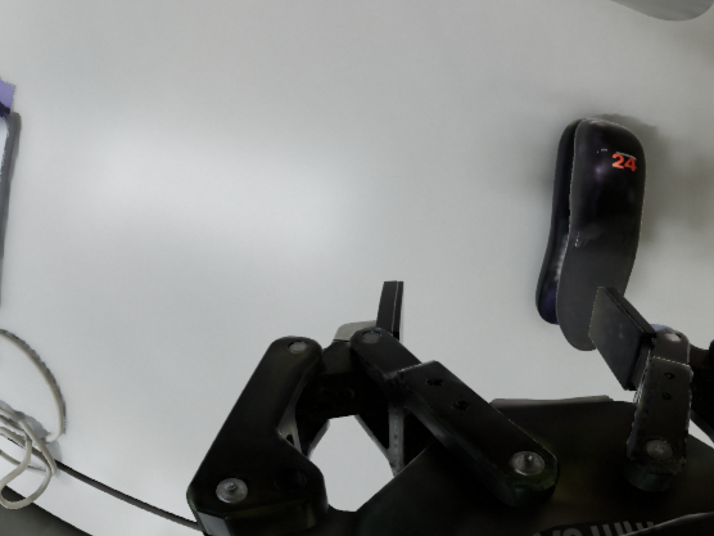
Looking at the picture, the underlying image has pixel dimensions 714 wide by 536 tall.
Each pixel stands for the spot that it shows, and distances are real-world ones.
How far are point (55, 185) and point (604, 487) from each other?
395 mm

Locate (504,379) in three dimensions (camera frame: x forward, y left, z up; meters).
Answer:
(0.304, -0.106, -0.082)

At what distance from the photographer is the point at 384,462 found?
0.349m

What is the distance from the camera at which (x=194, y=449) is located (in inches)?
15.01

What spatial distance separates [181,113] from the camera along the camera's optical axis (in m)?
0.270

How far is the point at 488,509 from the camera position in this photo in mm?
63

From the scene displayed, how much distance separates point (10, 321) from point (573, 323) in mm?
512

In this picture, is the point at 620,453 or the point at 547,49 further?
the point at 547,49

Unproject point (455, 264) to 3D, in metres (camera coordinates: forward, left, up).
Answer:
(0.278, -0.063, 0.002)

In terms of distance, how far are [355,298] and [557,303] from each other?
0.133 m

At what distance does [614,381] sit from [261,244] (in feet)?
0.916

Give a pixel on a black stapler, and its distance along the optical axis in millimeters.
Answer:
(602, 171), 196 millimeters

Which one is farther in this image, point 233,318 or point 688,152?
point 233,318

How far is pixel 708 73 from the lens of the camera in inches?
8.00

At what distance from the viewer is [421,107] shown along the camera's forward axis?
0.247 metres

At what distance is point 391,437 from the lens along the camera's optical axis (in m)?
0.100

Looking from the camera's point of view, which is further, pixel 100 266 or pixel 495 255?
pixel 100 266

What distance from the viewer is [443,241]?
0.899 feet
